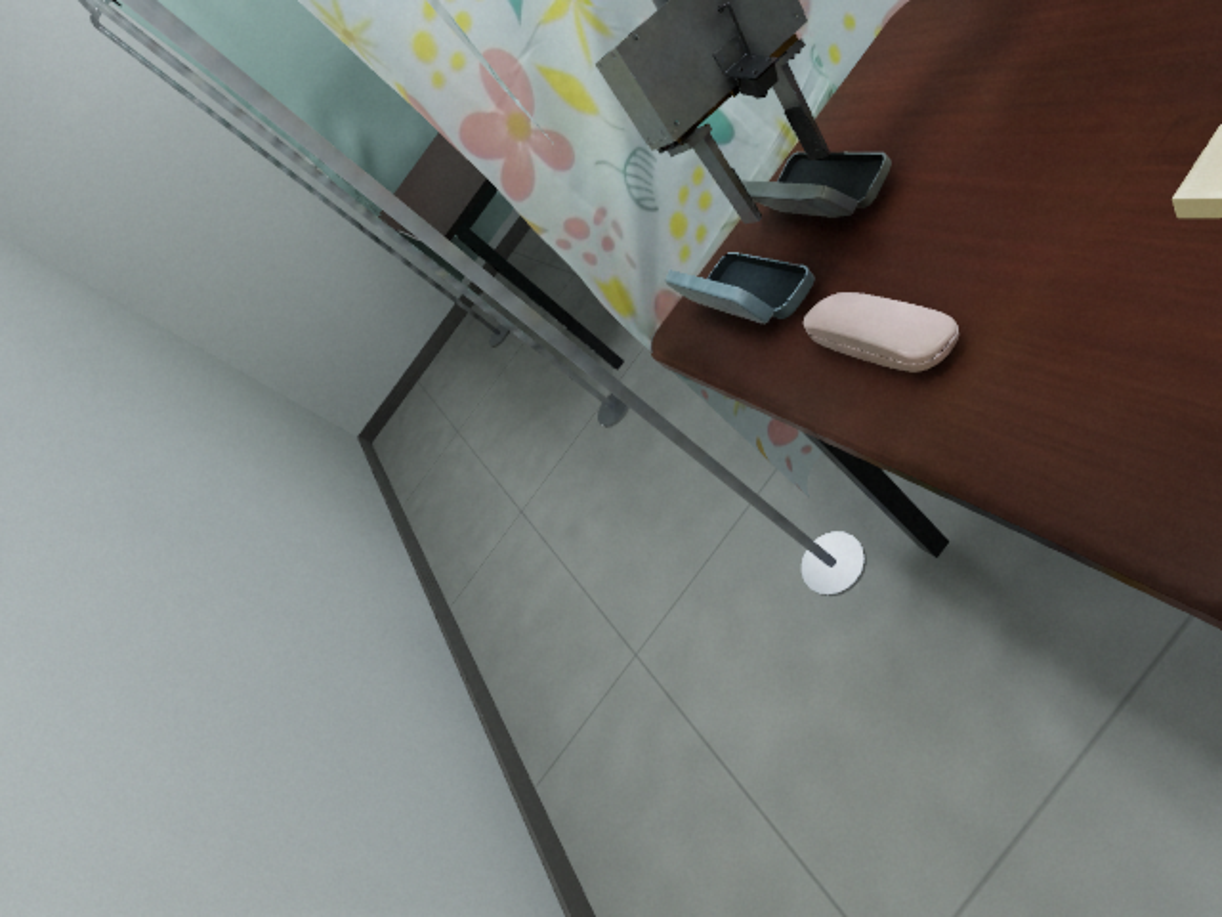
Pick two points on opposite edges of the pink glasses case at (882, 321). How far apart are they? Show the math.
True size ≈ 6.4 cm
Endpoints: (872, 362), (888, 298)
Apparent size = √((888 - 872)² + (362 - 298)²) = 66 px
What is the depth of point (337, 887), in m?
1.09
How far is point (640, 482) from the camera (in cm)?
201.8
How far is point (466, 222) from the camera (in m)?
2.01
